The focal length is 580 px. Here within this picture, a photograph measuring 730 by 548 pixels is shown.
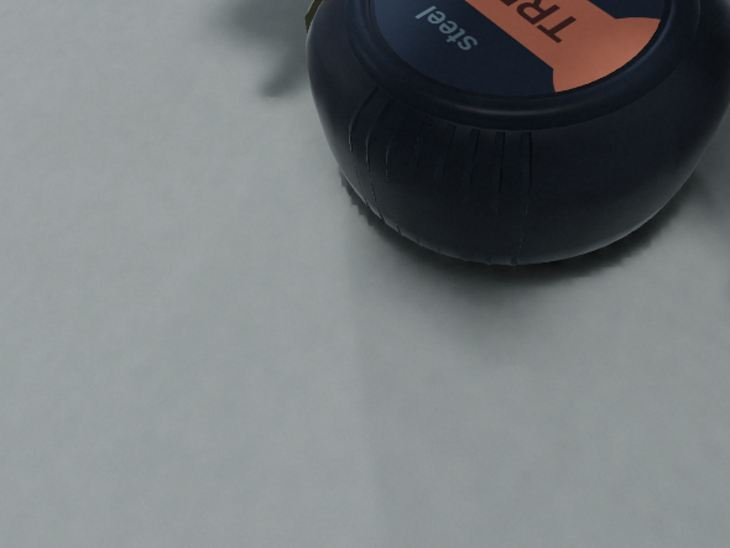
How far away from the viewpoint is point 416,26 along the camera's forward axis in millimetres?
79

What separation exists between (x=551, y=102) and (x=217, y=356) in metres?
0.067

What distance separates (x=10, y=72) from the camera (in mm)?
138

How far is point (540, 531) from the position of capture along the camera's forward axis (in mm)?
84

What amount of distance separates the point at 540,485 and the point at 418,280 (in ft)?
0.116

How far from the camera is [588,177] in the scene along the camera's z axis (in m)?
0.072

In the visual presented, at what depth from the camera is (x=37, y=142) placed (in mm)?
127

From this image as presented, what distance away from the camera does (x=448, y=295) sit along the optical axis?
0.099 metres

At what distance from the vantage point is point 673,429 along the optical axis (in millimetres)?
86

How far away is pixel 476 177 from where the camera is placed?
7.3 centimetres

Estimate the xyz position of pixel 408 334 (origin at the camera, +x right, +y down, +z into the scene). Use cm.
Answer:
(0.7, 0.9, 9.7)

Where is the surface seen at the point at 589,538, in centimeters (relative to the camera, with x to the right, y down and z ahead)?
(3.0, 3.4, 8.3)

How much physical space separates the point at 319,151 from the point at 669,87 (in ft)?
0.214

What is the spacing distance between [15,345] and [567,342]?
0.095 metres

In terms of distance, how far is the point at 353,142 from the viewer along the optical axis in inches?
3.23

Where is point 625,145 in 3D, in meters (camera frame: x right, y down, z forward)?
(0.032, -0.016, 0.070)

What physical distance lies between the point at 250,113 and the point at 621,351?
8.5 cm

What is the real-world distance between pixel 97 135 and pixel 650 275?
0.113 m
